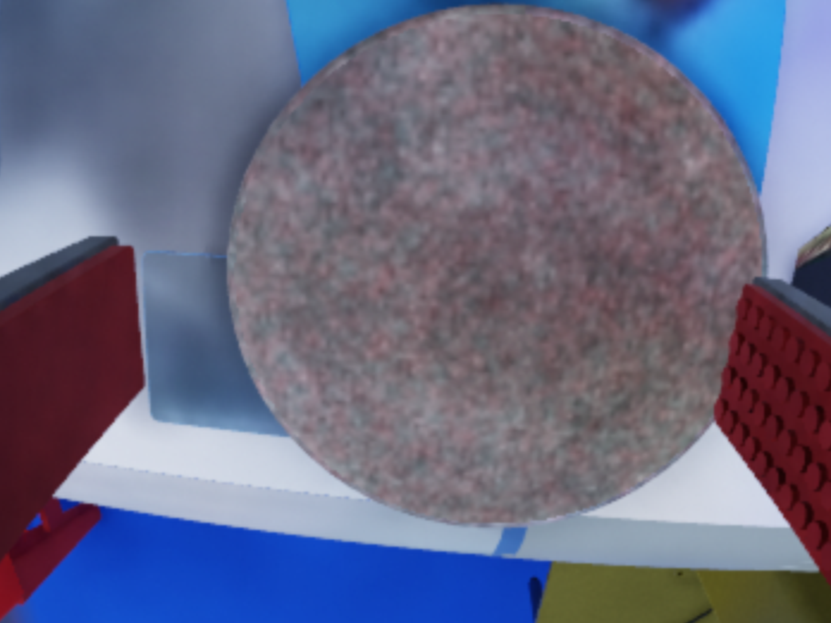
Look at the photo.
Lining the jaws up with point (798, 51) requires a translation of 117 millimeters right and 55 millimeters up.
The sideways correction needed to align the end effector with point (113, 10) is 102 millimeters left.
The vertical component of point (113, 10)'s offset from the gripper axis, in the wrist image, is 64 millimeters up.
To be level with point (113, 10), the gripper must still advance 114 millimeters.
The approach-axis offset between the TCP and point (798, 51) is 111 millimeters.
